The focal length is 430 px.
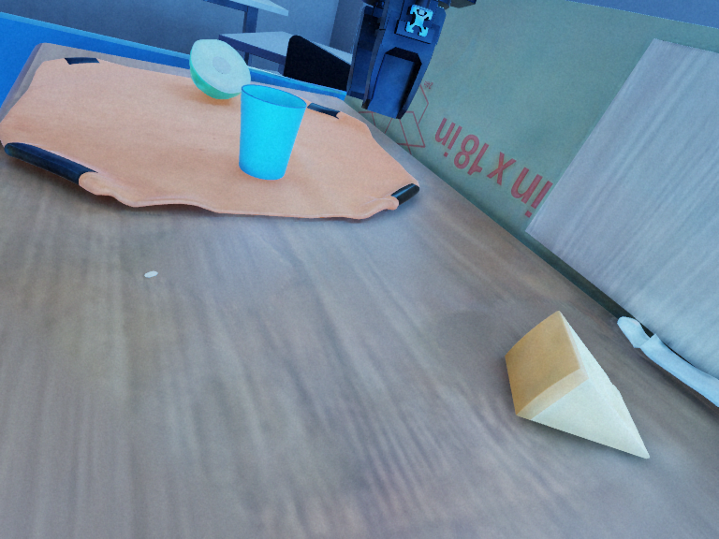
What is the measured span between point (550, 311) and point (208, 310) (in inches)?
7.59

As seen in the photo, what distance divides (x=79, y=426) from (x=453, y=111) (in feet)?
1.298

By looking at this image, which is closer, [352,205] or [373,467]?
[373,467]

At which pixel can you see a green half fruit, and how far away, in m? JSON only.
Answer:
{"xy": [216, 56], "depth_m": 0.406}

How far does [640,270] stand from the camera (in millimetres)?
268

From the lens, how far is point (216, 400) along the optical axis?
14.3 cm

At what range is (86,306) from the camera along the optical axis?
161mm

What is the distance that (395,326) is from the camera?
20.4 centimetres

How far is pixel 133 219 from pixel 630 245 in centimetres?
29.2

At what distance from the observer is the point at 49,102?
0.999 feet

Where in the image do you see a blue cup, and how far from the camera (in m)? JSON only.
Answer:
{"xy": [257, 139], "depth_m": 0.277}

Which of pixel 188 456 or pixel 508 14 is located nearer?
pixel 188 456

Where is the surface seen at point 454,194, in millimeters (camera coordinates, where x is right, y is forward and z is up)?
(86, 389, 68)

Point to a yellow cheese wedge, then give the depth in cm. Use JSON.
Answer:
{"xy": [562, 367], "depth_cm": 16.6}

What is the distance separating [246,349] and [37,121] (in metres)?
0.232

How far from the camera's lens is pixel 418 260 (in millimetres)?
264

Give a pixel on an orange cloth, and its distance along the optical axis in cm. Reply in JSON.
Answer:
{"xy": [120, 147], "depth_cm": 27.7}

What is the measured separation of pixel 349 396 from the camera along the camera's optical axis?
16.0 cm

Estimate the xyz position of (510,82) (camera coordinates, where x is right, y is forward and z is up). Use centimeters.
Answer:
(12.8, 36.6, 15.8)

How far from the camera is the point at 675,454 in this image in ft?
0.601

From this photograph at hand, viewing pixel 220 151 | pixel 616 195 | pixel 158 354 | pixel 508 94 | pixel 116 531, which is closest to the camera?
pixel 116 531
